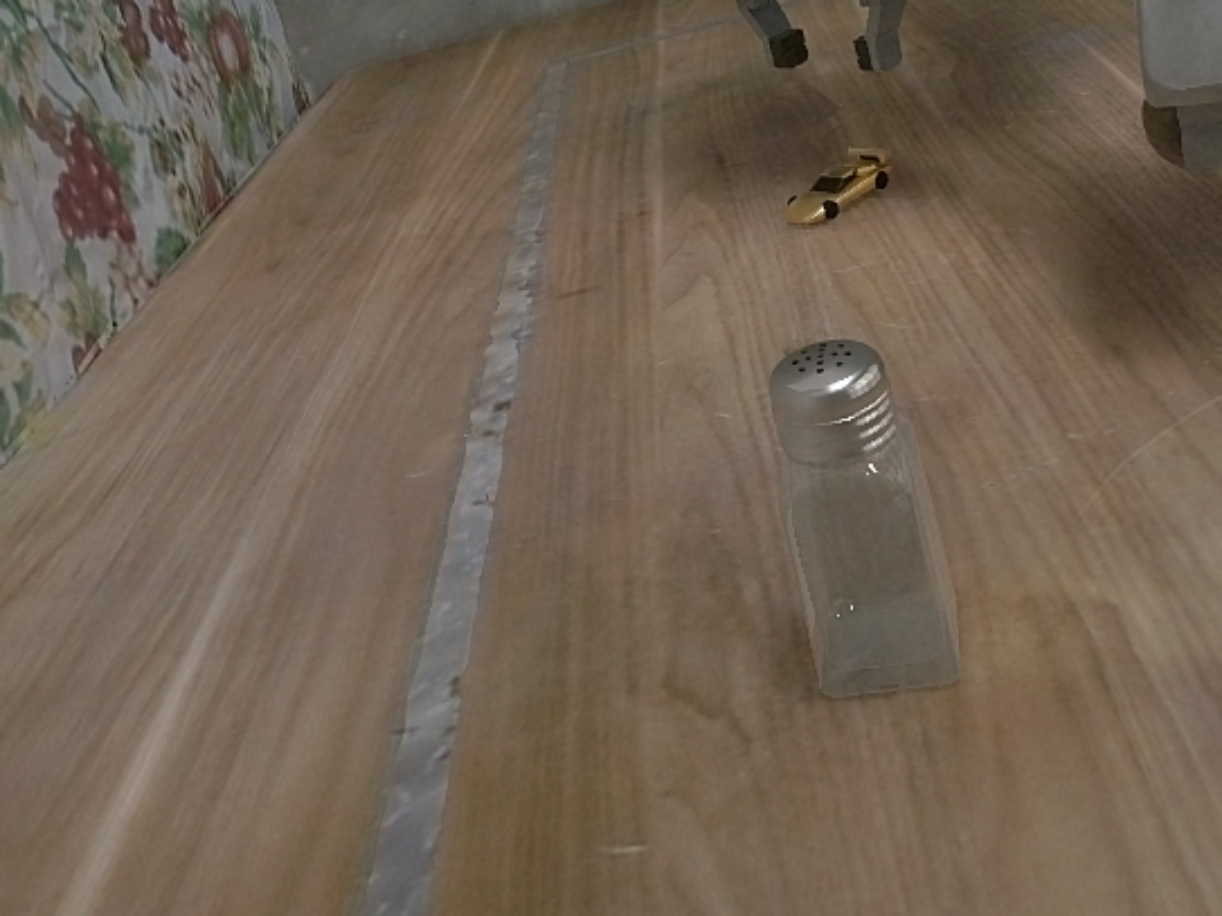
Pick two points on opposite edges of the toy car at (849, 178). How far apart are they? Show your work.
True size ≈ 6.8 cm
Edge pixels: (786, 218), (890, 153)
Apparent size = √((890 - 786)² + (218 - 153)²) = 123 px
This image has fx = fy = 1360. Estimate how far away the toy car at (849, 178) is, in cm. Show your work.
Distance = focal length × true size / apparent size = 1360 × 6.8 / 123 = 75.2 cm
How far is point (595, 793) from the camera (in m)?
0.378
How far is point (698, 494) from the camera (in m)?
0.505
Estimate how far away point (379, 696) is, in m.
0.443
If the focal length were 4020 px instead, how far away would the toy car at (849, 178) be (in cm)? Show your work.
Distance = focal length × true size / apparent size = 4020 × 6.8 / 123 = 222.2 cm
